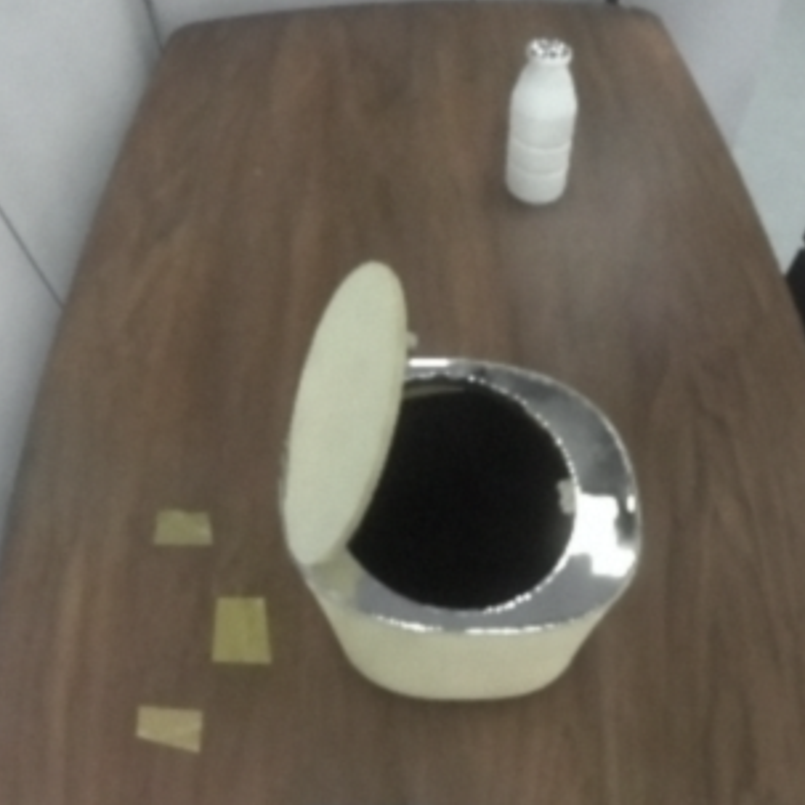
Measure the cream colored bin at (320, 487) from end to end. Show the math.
Physical size ≈ 14.1 cm
Edges: (292, 415), (598, 618)
Size in pixels = √((598 − 292)² + (618 − 415)²) = 367 px
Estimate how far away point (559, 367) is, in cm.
48.3
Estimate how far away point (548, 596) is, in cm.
26.8
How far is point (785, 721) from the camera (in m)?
0.36
